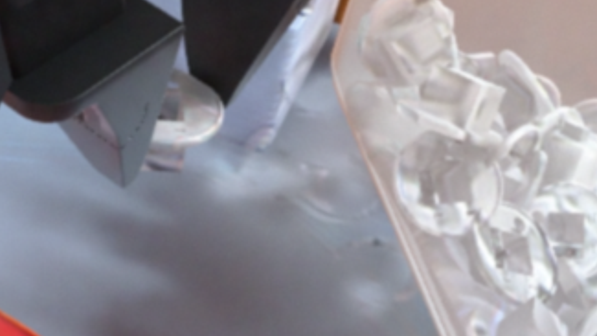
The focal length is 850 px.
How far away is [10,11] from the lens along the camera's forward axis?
0.401ft

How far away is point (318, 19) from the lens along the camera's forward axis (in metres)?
0.40

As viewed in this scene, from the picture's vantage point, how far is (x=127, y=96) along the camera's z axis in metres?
0.15

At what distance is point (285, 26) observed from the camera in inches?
7.97
